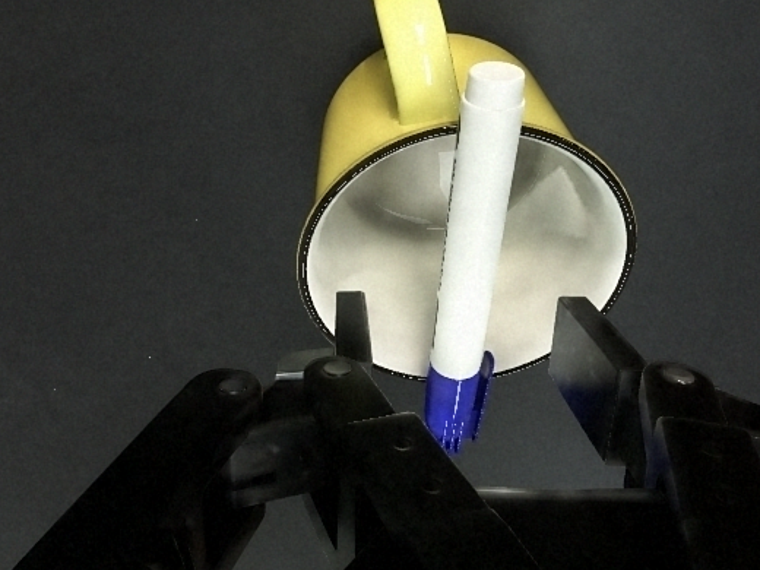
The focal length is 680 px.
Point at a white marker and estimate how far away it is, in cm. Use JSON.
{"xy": [469, 282], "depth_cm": 18.1}
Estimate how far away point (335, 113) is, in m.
0.234
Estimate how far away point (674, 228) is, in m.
0.291
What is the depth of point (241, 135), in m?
0.272
